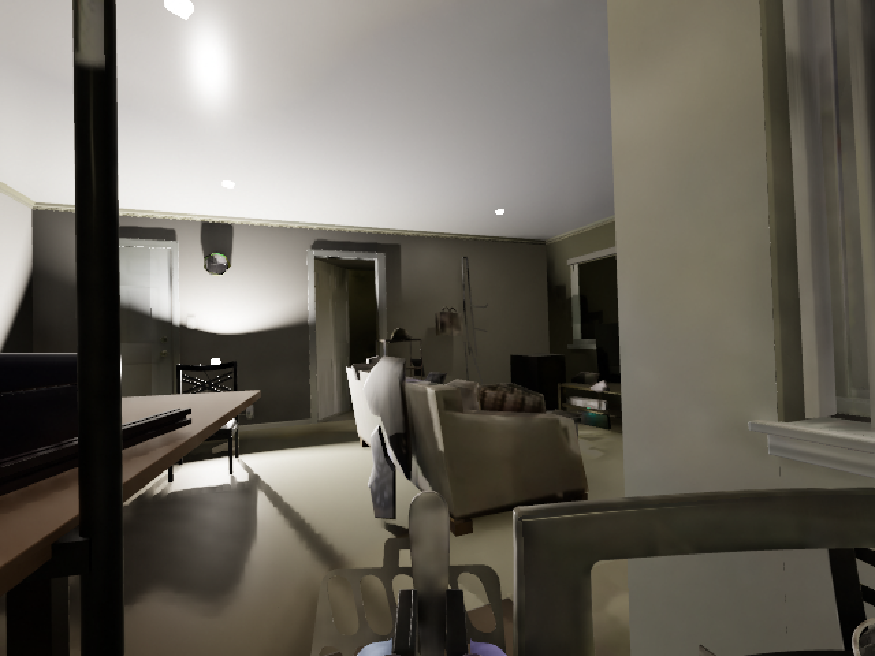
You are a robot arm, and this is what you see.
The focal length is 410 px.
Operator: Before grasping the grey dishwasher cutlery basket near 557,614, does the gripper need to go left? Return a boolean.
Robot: False
